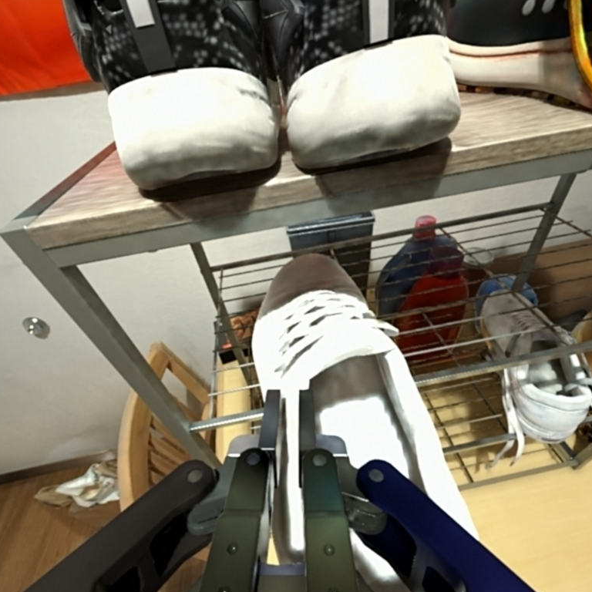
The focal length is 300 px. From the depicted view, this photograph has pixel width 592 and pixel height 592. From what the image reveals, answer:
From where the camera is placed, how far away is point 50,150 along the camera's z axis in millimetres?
697

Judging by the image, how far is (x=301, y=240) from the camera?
2.480ft

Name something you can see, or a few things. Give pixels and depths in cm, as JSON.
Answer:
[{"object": "metal shoe rack", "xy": [49, 238], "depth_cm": 15.6}]

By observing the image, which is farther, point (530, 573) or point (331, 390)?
point (530, 573)

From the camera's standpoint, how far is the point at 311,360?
0.151 m

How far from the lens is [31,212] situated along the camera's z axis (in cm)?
16.8

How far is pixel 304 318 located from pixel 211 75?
0.122m

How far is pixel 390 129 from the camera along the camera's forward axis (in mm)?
123

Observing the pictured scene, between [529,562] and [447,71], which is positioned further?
[529,562]

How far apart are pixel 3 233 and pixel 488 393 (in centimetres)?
86.5

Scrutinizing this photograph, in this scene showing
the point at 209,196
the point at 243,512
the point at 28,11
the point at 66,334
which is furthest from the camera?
the point at 66,334

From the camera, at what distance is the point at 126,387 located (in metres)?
1.202

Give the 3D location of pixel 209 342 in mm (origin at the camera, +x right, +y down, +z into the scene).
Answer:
(-316, 180, 1121)

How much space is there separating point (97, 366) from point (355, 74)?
128.7cm

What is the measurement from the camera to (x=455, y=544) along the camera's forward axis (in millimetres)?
76

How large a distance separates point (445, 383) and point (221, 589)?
801 millimetres

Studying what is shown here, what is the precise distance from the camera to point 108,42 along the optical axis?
0.394 ft

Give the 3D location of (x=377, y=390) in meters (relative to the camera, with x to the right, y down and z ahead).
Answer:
(0.058, 0.068, 0.211)
